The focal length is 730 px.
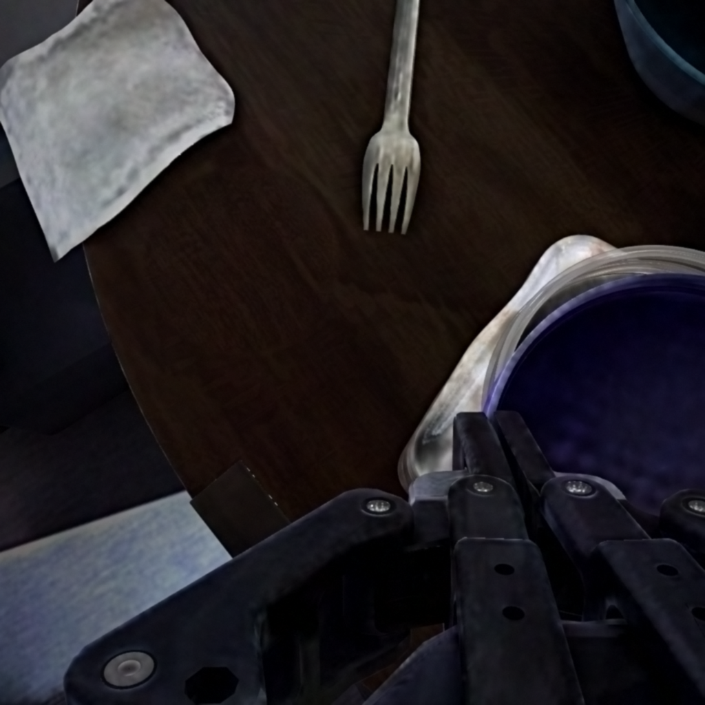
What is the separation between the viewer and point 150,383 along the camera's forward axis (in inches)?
13.48

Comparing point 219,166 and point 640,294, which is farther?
point 219,166

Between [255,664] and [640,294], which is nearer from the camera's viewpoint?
[255,664]

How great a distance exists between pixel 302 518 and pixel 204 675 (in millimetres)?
34

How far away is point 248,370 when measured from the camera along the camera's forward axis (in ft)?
1.127

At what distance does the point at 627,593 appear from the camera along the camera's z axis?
0.092 m

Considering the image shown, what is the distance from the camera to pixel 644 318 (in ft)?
0.601

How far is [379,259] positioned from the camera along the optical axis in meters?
0.354

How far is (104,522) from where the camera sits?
1020 millimetres

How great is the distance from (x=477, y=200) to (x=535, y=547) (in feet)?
0.928

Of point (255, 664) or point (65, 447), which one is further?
point (65, 447)

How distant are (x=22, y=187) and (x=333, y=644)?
0.921 meters

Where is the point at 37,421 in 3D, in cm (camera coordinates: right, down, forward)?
(-41.3, 9.0, 95.4)

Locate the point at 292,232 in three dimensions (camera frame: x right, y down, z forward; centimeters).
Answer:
(-3.0, -5.9, 35.8)

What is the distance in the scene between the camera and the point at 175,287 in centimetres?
35.2

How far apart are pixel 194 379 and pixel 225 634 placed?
261mm

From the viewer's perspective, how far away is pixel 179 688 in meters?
0.081
